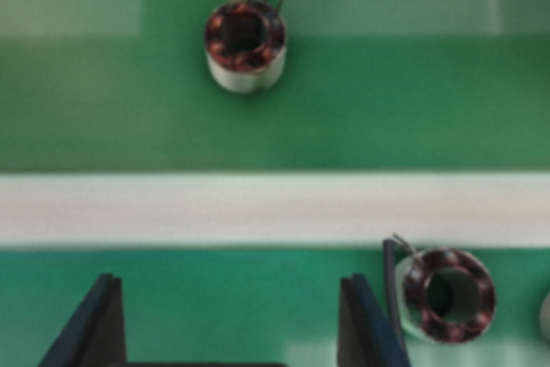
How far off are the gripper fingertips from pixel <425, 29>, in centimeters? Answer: From the fingertips, the distance to pixel <425, 29> comes to 23.9cm.
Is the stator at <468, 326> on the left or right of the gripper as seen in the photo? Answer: The lateral correction needed for the stator at <468, 326> is to the right.
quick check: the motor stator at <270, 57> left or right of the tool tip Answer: Horizontally, the motor stator at <270, 57> is offset from the gripper to the right.
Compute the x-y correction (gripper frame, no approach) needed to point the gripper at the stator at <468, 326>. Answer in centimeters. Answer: To center the stator at <468, 326> on the tool axis, the gripper moves 10.7cm to the right and 5.9cm down.
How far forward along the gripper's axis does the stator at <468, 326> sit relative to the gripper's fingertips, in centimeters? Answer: To be level with the stator at <468, 326>, the gripper must still advance 8.8cm.
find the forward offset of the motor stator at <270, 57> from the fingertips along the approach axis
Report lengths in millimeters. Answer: Projected onto the approach axis, the distance from the fingertips to the motor stator at <270, 57> comes to 154mm.
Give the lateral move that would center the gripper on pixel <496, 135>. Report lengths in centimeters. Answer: Laterally, pixel <496, 135> lies away from the gripper tips by 14.5cm to the right.
